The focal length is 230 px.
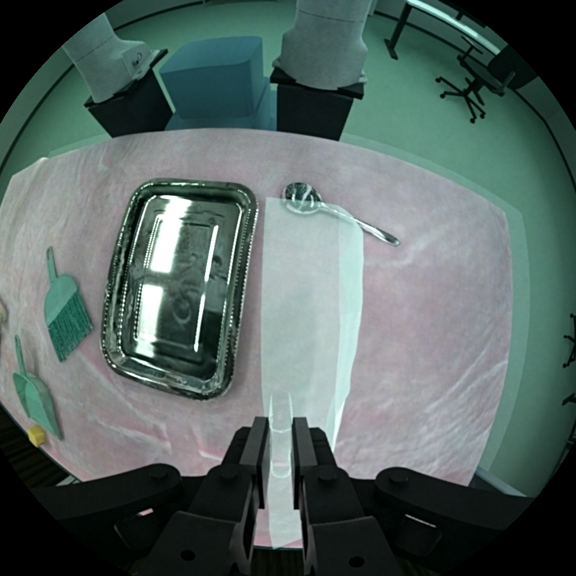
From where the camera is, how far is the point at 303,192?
0.263 m

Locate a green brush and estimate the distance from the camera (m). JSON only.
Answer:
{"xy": [64, 297], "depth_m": 0.230}

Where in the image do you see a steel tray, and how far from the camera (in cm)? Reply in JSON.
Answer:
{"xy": [164, 276], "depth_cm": 24.8}

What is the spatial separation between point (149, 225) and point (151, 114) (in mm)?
455

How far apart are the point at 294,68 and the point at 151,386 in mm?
526

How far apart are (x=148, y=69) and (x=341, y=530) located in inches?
28.34

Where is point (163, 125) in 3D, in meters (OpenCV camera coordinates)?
(-0.368, -0.481, 0.474)

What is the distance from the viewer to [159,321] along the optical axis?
0.794ft

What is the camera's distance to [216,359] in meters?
0.241

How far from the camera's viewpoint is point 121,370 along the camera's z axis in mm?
215

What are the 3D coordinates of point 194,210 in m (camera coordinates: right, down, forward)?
(-0.117, -0.097, 0.257)

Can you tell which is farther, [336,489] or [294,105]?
[294,105]

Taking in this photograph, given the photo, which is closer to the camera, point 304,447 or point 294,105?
point 304,447

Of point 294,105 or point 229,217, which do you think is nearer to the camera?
point 229,217

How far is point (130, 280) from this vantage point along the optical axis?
0.801ft

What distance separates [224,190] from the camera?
0.808 feet

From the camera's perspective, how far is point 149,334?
0.240 m

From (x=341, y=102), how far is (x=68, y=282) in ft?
1.808

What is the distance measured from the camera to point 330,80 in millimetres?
265
